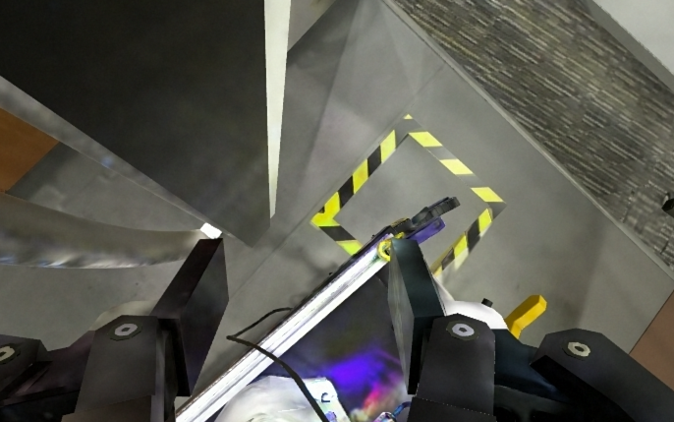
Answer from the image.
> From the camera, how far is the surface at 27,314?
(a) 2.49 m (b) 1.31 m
b
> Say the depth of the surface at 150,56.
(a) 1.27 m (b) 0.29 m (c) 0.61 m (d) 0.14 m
d
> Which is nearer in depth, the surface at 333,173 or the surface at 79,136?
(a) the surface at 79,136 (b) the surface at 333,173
a
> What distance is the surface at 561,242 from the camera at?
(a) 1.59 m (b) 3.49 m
a
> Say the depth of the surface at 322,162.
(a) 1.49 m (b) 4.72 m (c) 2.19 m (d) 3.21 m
a
